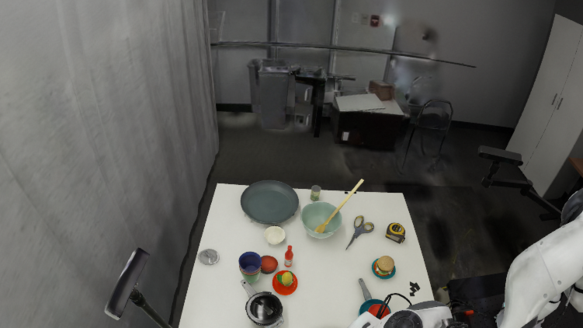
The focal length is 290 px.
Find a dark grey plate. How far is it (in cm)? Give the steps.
Location: (278, 208)
Edges: (240, 202), (298, 202)
Span in pixels = 298 − 240 = 58 px
Real span ≈ 25.7 cm
Distance = focal length × real span ÷ span in pixels = 290 × 25.7 ÷ 58 = 128.5 cm
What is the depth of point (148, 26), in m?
1.118
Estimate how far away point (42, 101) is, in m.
0.552
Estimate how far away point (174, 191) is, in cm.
159.7
